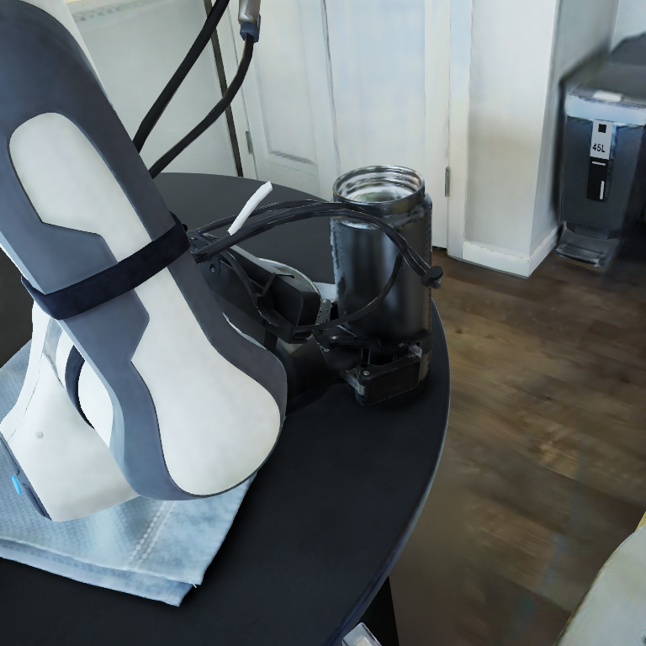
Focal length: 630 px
<question>How far from the surface at 315,120 is the surface at 549,293?</question>
<answer>Approximately 1.03 m</answer>
<question>What distance separates the surface at 97,637 from the camera?</question>
<answer>Approximately 0.45 m</answer>
<question>Say which is nearer to the lens: the surface at 402,149 or the surface at 17,397.</question>
<answer>The surface at 17,397</answer>
<question>Say the depth of the surface at 458,286.</question>
<answer>Approximately 2.10 m</answer>
<question>Can you measure the surface at 17,397 to the surface at 402,149?</question>
<answer>Approximately 1.75 m</answer>
<question>Report the depth value at the surface at 549,293.</question>
<answer>Approximately 2.02 m</answer>
<question>From where this photo was taken, how far away is the surface at 315,120?</question>
<answer>Approximately 2.31 m</answer>
